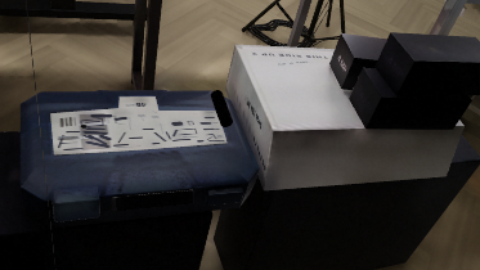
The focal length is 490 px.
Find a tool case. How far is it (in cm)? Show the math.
Location: (203, 170)
Edge pixels: (20, 160), (253, 155)
Apparent span = sqrt((253 - 20)**2 + (160 - 155)**2) = 233 px
Actual span ~ 37.5 cm
Depth = focal length * actual span / apparent span = 490 * 37.5 / 233 = 78.9 cm
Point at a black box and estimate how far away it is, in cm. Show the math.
Location: (445, 66)
Edge pixels: (436, 95), (439, 34)
Apparent span = sqrt((439 - 436)**2 + (95 - 34)**2) = 61 px
Actual span ~ 11.4 cm
Depth = focal length * actual span / apparent span = 490 * 11.4 / 61 = 91.6 cm
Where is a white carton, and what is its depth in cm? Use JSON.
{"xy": [282, 97], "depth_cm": 90.7}
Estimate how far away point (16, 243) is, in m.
0.761
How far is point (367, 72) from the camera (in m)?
0.899
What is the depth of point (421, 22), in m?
2.685
